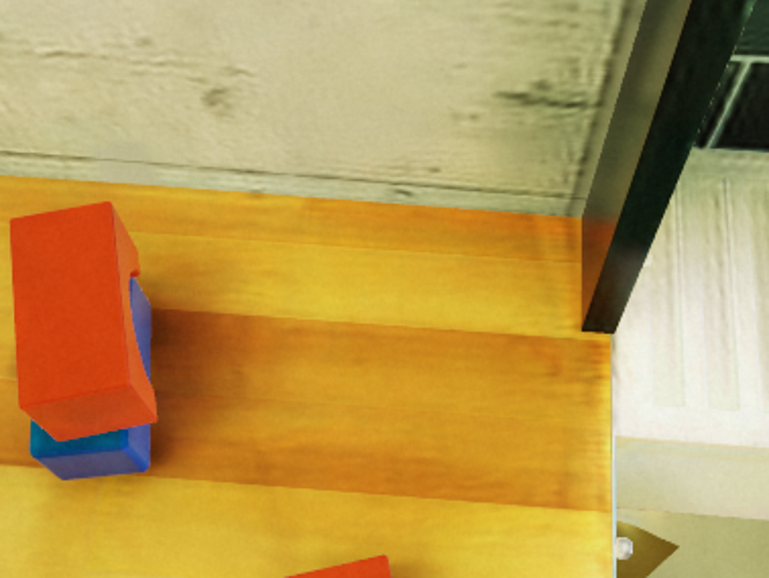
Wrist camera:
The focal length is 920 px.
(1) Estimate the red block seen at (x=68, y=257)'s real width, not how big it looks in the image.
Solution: Around 31 millimetres
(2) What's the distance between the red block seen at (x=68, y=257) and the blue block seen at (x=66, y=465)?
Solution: Around 64 millimetres
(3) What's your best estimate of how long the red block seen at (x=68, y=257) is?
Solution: Around 66 millimetres
